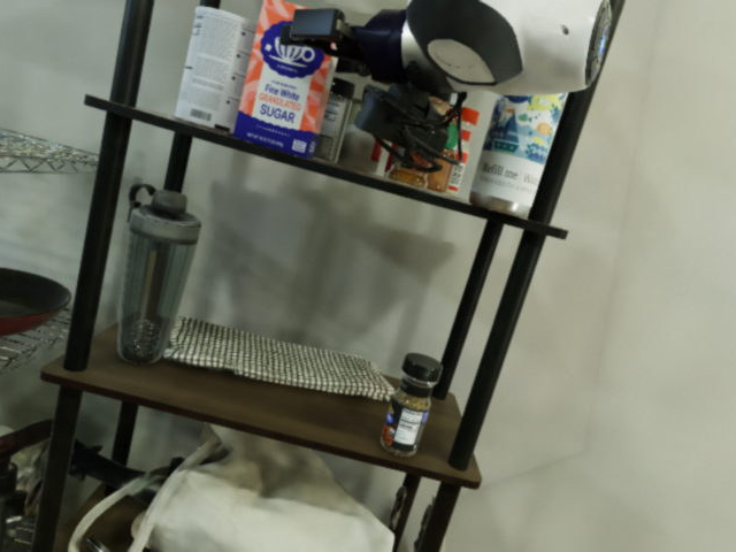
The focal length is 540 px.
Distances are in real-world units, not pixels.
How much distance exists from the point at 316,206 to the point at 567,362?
59.7 cm

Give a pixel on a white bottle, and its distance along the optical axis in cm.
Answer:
(529, 122), 60.1 cm

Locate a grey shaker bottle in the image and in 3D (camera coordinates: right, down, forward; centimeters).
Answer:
[168, 276], at (-27.4, 0.1, 74.5)

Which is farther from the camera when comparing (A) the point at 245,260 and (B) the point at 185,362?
(A) the point at 245,260

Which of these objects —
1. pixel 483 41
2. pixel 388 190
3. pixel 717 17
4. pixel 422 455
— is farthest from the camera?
pixel 717 17

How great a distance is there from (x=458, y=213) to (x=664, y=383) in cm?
55.5

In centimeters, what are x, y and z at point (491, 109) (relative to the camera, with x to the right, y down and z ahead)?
(23.3, -31.3, 100.7)

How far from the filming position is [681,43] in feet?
3.207

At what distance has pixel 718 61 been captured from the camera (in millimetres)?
981

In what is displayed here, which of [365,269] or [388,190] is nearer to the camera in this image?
[388,190]

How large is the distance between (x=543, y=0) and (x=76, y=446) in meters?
0.957

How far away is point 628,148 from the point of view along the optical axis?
1.013m

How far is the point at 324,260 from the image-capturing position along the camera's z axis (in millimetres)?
1066

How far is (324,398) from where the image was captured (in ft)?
2.733

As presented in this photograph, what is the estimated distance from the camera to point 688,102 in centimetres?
99.5

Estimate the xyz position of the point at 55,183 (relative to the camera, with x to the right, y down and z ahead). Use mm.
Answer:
(-603, -179, 1054)

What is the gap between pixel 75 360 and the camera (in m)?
0.708

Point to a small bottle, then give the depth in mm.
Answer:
(404,415), 708 mm

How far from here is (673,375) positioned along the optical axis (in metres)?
1.088

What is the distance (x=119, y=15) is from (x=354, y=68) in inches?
23.58
